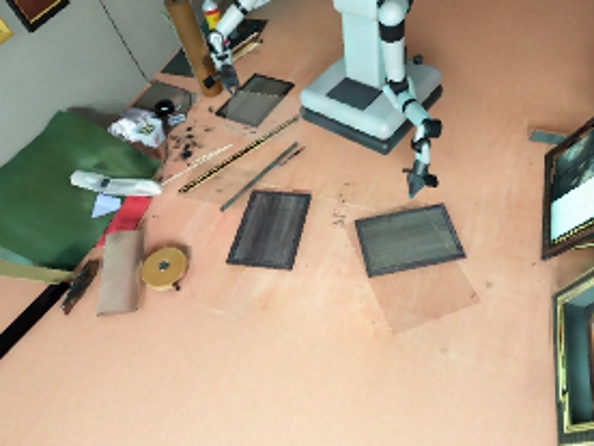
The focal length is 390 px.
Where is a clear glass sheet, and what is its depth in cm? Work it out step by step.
Location: (431, 274)
Edges: (370, 282), (447, 247)
Span in the image = √((447 − 370)² + (282 − 247)²) = 85 px
Actual span ≈ 31.0 cm
Distance = focal length × actual span ÷ span in the image = 390 × 31.0 ÷ 85 = 142.2 cm
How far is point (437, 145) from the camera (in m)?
1.738
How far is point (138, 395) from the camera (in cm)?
123.8
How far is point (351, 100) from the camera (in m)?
1.643
